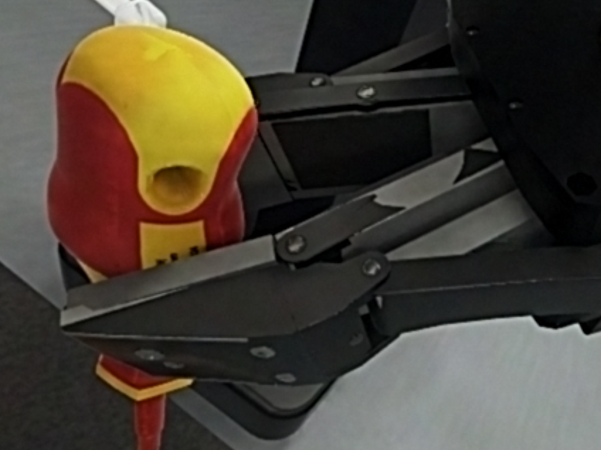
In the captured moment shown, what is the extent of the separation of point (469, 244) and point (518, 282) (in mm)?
13

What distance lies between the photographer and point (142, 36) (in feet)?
0.265

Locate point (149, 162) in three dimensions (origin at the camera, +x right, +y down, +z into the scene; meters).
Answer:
(-0.019, -0.009, 0.079)

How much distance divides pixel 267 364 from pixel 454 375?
1261mm

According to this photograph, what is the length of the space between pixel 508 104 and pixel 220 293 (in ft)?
0.209

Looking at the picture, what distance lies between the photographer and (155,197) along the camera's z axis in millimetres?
85

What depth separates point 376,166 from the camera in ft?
0.378

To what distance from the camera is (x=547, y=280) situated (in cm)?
6.9

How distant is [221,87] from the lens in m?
0.080

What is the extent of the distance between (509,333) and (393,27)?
3.677 ft

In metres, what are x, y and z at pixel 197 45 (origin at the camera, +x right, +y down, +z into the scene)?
(-0.012, -0.028, 0.084)

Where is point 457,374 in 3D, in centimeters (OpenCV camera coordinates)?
(48.2, 45.1, 118.4)

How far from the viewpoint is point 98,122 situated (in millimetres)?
77

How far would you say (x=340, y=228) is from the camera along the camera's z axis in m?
0.086

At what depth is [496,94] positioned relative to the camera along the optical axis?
7.8cm

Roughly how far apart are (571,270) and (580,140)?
0.079 ft

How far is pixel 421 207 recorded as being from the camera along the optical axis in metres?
0.085
